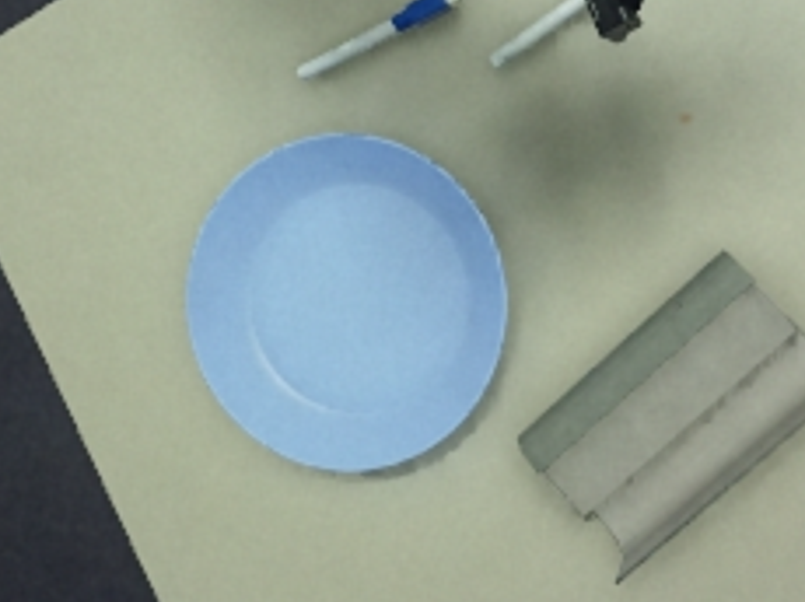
> Does a 10 centimetres opening suffice to grasp the grey open glasses case seen at (670, 362) across its width? Write 1 for yes and 0 for no.
1
> The blue plate seen at (288, 337) — how wide is it in reality? Use centimetres. Tell me briefly.
roughly 18.8 centimetres
> How long does the grey open glasses case seen at (670, 362) measure from end to end? Use centimetres. Tell me briefly.
About 15.0 centimetres, I think.
> Which object, the grey open glasses case seen at (670, 362) or the blue plate seen at (288, 337), has more distance to the camera? Answer in a sentence.
The blue plate sits farther back.
